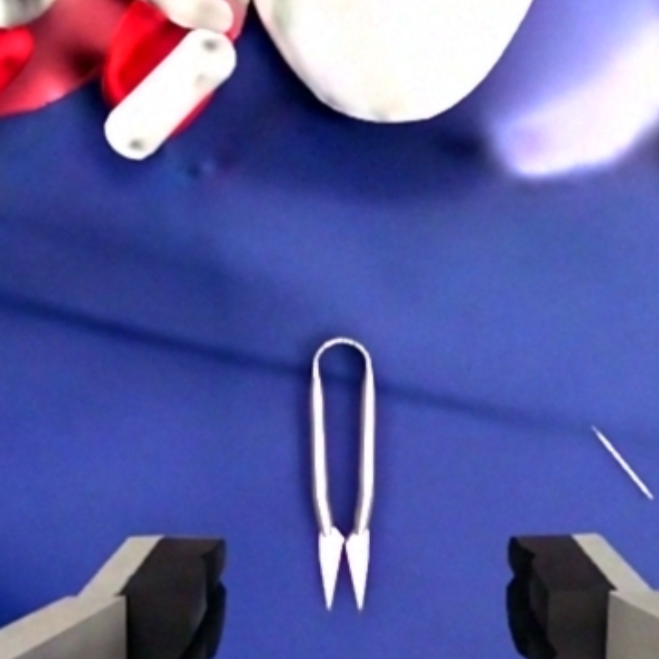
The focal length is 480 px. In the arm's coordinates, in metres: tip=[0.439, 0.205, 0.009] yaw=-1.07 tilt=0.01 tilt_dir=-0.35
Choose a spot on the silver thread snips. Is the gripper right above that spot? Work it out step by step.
Silver thread snips: pixel (357, 545)
Spot straight below the gripper: (360, 421)
Offset right in the image ≈ 0.000 m
Offset up in the image ≈ -0.042 m
Image right, in the arm's axes = (cos(yaw), sin(yaw)) = (cos(-1.07), sin(-1.07)) = (0.480, -0.877)
Image up, in the arm's axes = (-sin(yaw), cos(yaw)) = (0.877, 0.480)
Move = offset right * image right + offset up * image up = 0.000 * (0.480, -0.877) + (-0.042) * (0.877, 0.480) = (-0.037, -0.020) m
New position = tip + move = (0.439, 0.205) + (-0.037, -0.020) = (0.402, 0.185) m
Length of the move = sqrt((-0.037)^2 + (-0.020)^2) = 0.042 m
Lined up (within 0.02 m)? 0.042 >= 0.02, so no
